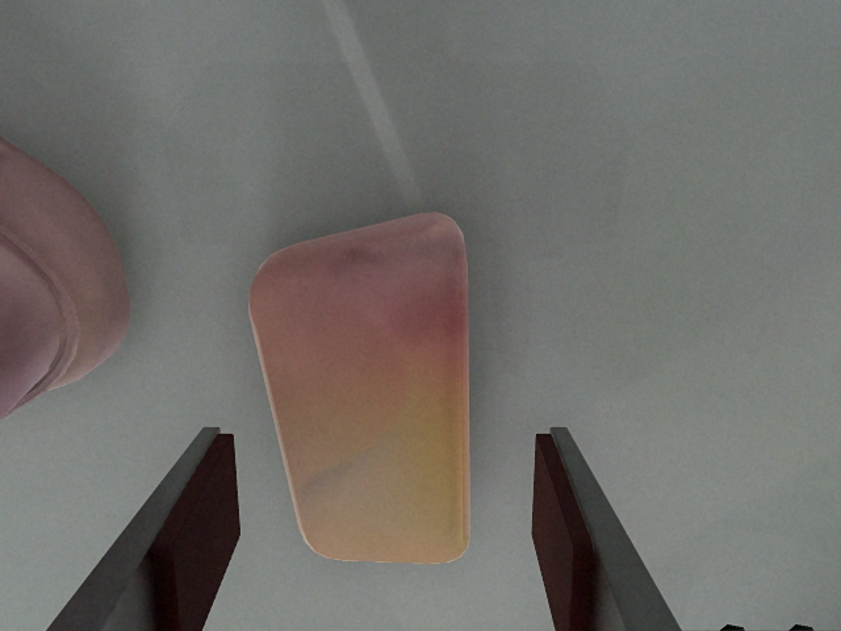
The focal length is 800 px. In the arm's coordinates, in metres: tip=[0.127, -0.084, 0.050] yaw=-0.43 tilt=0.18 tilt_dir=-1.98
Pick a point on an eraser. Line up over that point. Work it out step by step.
Eraser: at (397, 418)
Where the gripper would land: (386, 459)
Offset right in the picture ~ 0.002 m
Offset up in the picture ~ 0.011 m
Picture right, in the arm's axes = (cos(yaw), sin(yaw)) = (cos(-0.43), sin(-0.43)) = (0.909, -0.417)
Picture up, in the arm's axes = (-sin(yaw), cos(yaw)) = (0.417, 0.909)
Move = offset right * picture right + offset up * picture up = 0.002 * (0.909, -0.417) + 0.011 * (0.417, 0.909) = (0.006, 0.009) m
Goal = tip + move = (0.127, -0.084) + (0.006, 0.009) = (0.133, -0.075) m
Distance to move = sqrt(0.006**2 + 0.009**2) = 0.011 m
Lined up already (within 0.02 m)? 0.011 < 0.02, so yes
